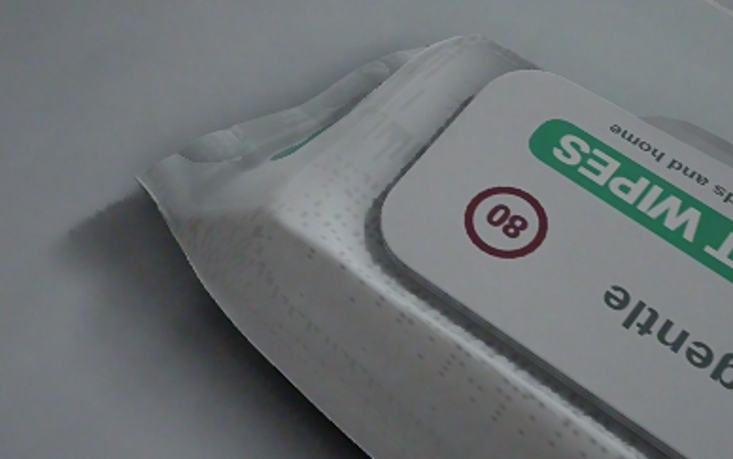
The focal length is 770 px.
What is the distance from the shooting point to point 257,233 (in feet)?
0.568

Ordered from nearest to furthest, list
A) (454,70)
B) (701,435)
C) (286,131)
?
(701,435)
(454,70)
(286,131)

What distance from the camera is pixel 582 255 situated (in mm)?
160

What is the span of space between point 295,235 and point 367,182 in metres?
0.021

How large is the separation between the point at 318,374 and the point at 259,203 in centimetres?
4.1

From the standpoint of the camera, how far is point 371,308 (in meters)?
0.160

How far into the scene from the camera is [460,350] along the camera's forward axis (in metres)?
0.152

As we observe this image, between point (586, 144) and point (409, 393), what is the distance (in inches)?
2.70

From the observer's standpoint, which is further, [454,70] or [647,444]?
[454,70]

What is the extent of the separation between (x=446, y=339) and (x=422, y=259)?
0.059ft

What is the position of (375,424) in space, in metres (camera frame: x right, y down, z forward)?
(0.002, 0.043, 0.172)

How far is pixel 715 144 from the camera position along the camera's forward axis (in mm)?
171

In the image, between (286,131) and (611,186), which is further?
(286,131)

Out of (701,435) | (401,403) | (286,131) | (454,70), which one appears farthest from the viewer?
(286,131)

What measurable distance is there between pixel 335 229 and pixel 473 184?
3.2cm

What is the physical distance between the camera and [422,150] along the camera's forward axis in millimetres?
181

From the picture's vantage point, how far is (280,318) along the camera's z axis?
17.7 centimetres

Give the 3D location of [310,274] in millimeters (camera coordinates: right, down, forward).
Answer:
(-12, 10, 167)

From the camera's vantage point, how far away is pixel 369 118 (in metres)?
0.183

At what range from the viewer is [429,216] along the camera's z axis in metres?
0.166

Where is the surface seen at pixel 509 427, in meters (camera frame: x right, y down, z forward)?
(0.027, 0.038, 0.149)

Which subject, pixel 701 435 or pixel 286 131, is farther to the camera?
pixel 286 131
